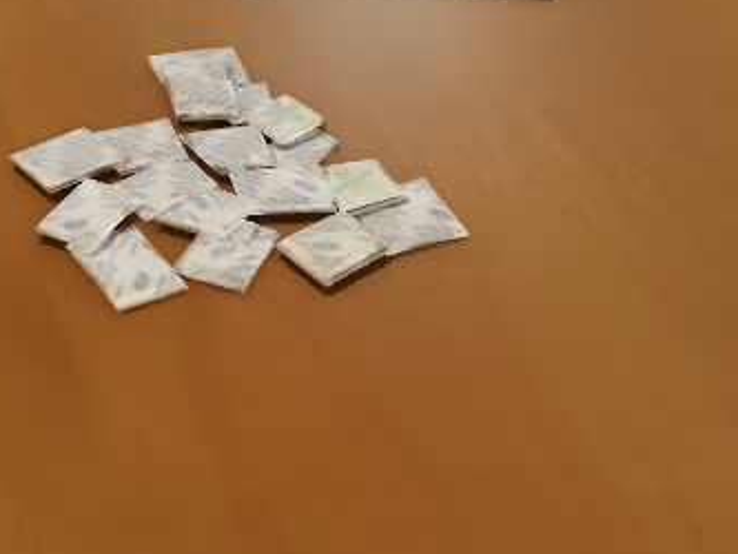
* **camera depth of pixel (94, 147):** 671 millimetres
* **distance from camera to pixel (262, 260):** 635 millimetres
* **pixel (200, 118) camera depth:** 696 millimetres
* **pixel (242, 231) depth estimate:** 646 millimetres
